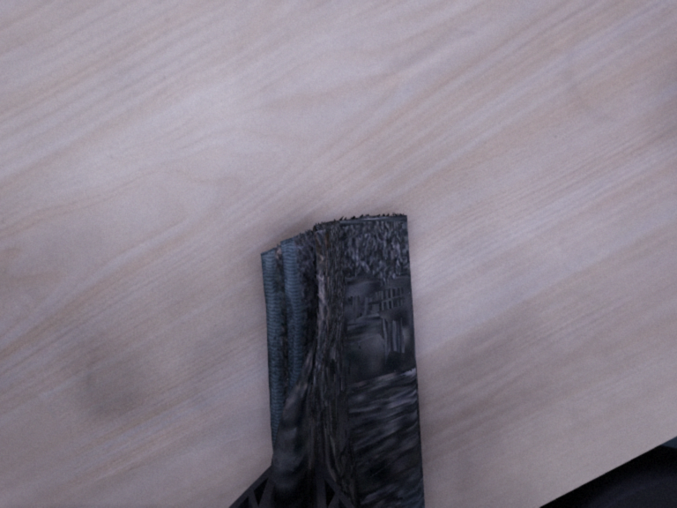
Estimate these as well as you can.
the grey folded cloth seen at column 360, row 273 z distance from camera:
12 cm.
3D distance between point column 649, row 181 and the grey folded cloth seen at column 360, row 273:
16 cm.
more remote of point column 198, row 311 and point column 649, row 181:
Point column 649, row 181.
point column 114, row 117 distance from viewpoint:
12 cm.
